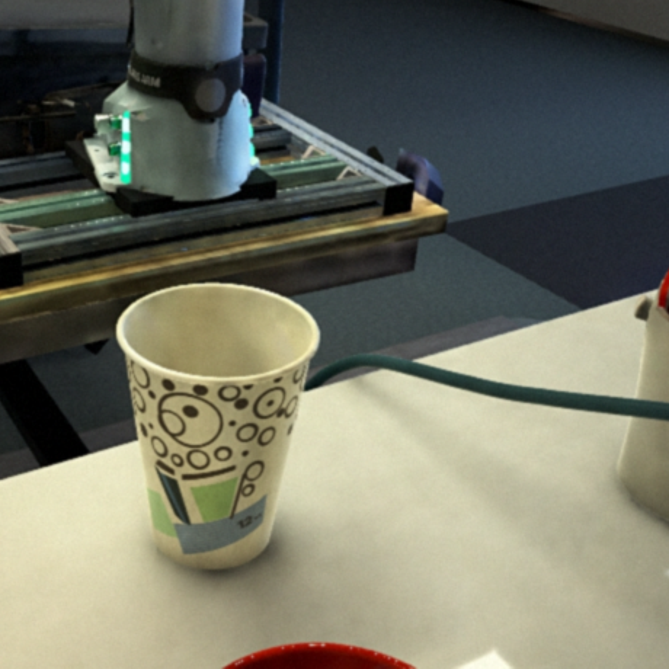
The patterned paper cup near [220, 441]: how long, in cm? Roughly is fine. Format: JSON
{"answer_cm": 13}
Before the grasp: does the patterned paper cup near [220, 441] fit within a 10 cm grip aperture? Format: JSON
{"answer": true}
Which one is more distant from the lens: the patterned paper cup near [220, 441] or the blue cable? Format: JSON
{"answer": "blue cable"}
